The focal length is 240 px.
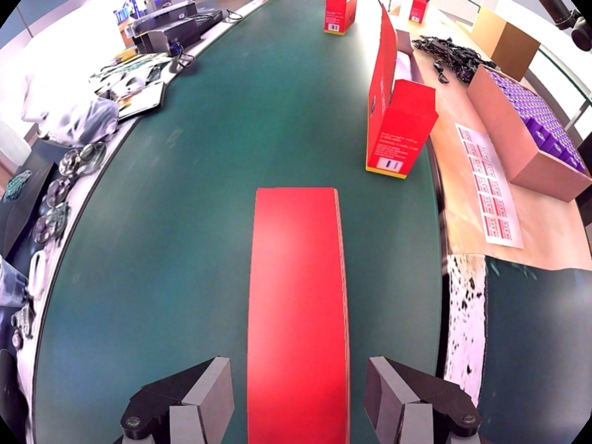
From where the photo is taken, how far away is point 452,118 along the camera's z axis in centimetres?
28.2

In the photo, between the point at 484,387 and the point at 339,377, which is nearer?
the point at 339,377

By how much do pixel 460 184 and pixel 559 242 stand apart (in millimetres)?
197

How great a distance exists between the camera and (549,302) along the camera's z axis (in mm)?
162

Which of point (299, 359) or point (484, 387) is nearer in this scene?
point (299, 359)

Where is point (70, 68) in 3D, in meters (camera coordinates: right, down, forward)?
(-0.400, -0.273, 0.235)

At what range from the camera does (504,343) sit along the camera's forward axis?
15.2 centimetres

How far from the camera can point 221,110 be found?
291 mm

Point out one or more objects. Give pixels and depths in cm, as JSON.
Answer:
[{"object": "cardboard battery tray", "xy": [517, 147], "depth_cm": 21.3}, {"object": "red box", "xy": [300, 223], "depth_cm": 12.0}, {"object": "dark angular panel", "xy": [35, 189], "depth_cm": 22.5}, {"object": "white sticker sheet", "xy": [496, 219], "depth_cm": 20.7}, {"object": "white bag", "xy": [69, 124], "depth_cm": 22.6}]

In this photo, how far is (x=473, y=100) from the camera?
30.4cm

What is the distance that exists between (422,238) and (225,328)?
190 millimetres

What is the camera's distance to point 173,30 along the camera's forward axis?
1.155ft

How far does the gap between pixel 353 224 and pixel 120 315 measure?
0.766 feet

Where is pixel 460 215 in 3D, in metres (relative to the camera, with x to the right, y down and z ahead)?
(0.168, -0.007, 0.210)

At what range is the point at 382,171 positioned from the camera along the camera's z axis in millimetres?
235

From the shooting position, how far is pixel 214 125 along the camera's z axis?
0.277 meters

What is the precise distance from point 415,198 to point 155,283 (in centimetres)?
26.3

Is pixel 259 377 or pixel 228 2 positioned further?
pixel 228 2
